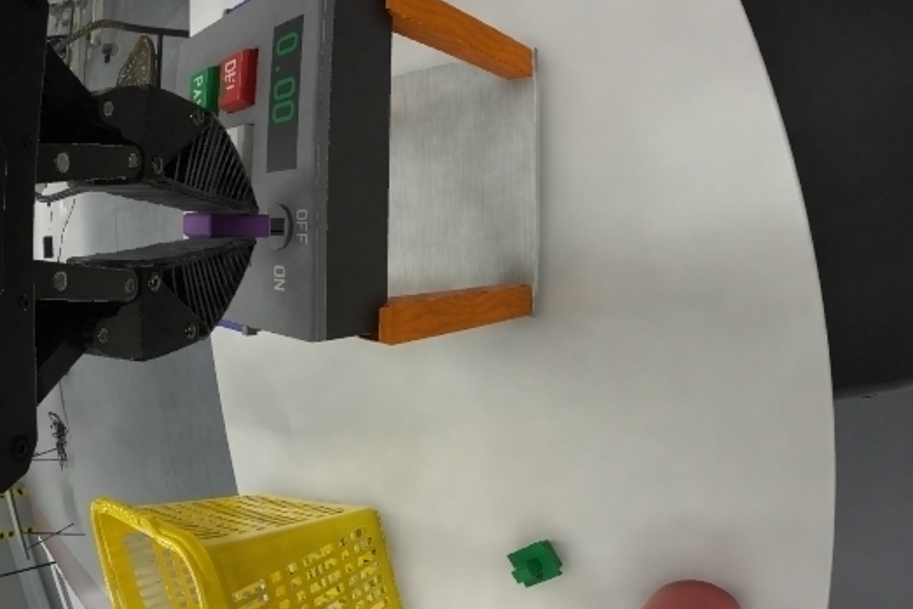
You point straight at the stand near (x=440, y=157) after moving 74 mm to the right and 48 mm up.
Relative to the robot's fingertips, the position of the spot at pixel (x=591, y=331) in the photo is lower.
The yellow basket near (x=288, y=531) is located 266 mm from the end effector's fingertips.
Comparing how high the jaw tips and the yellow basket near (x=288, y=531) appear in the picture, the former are higher.
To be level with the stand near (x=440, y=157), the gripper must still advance 185 mm.
